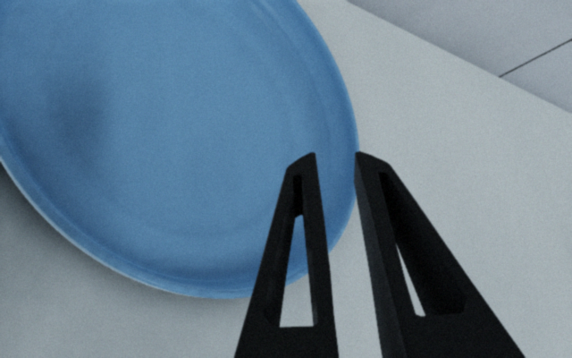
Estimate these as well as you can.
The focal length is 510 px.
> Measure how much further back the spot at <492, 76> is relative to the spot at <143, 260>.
0.322 m
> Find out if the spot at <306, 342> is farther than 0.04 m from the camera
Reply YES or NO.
YES
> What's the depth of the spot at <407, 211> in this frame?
0.104 m
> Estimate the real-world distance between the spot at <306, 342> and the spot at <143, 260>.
0.144 m
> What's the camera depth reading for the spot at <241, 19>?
0.297 m
